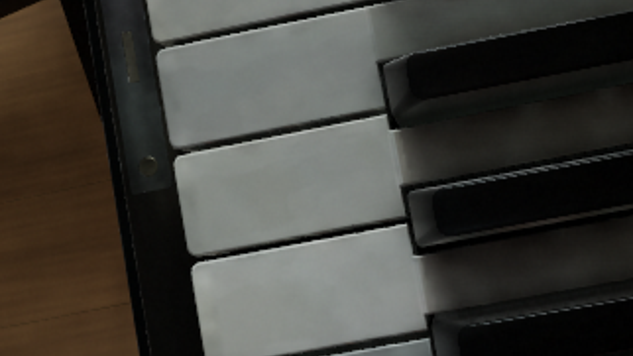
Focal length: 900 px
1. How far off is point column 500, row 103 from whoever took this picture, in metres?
About 0.195 m
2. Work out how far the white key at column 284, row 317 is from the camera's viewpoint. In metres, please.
About 0.192 m
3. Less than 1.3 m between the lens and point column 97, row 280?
Yes
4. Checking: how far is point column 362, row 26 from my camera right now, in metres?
About 0.193 m
